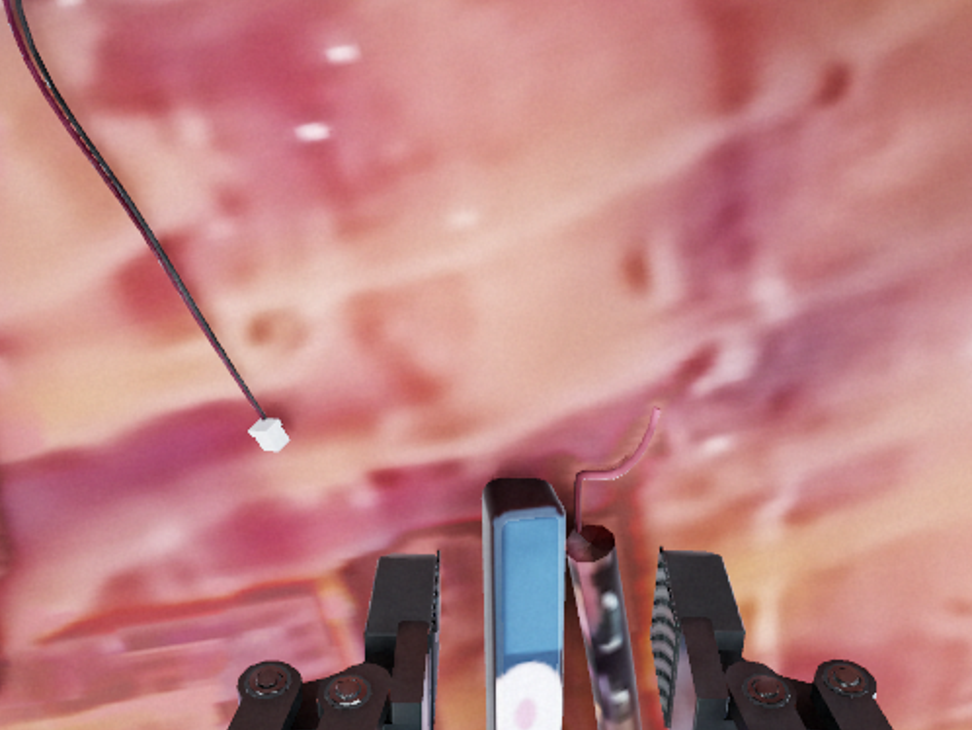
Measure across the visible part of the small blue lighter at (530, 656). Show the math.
True span ~ 1.3 cm
Edges: (486, 656), (564, 656)
Span in the image = 564 - 486 = 78 px
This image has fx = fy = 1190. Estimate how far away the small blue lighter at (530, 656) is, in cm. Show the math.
Distance = focal length * true span / span in the image = 1190 * 1.3 / 78 = 19.8 cm
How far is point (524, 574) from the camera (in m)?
0.193
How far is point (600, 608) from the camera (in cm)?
19.8
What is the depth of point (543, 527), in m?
0.190
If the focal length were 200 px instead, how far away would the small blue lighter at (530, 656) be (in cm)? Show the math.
Distance = focal length * true span / span in the image = 200 * 1.3 / 78 = 3.3 cm
